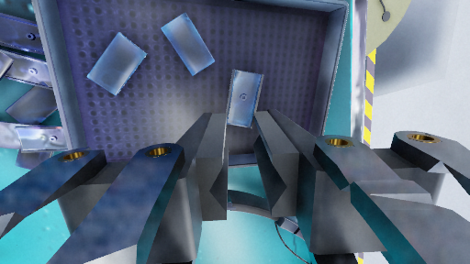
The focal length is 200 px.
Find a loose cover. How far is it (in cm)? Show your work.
Location: (110, 64)
Edge pixels: (100, 86), (133, 43)
Apparent size = sqrt((133 - 100)^2 + (86 - 43)^2) = 54 px
Real size: about 2.8 cm
Distance = focal length * real size / apparent size = 200 * 2.8 / 54 = 10.4 cm
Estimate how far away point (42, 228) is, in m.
0.142
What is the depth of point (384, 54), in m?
1.070
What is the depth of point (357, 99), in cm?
17.0
